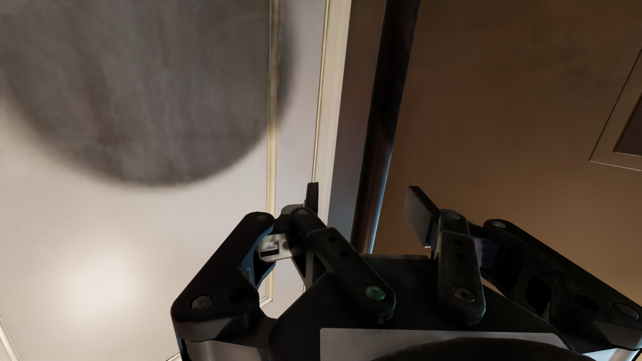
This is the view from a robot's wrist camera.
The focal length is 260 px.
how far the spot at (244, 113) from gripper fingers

32.5 cm

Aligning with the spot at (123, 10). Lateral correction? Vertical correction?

24.2 cm left, 13.9 cm up

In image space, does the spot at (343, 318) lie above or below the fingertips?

below

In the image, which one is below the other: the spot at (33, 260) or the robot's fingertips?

the spot at (33, 260)

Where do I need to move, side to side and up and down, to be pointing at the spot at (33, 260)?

35.0 cm left, 12.0 cm down

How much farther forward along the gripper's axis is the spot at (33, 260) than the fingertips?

8.1 cm

